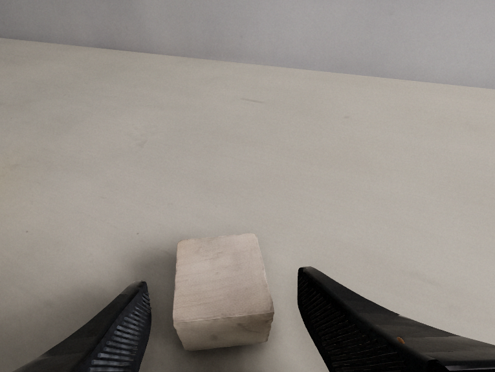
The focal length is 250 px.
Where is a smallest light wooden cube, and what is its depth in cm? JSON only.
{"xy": [203, 295], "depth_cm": 10.4}
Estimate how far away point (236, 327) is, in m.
0.106
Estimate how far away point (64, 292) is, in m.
0.149
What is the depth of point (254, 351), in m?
0.122
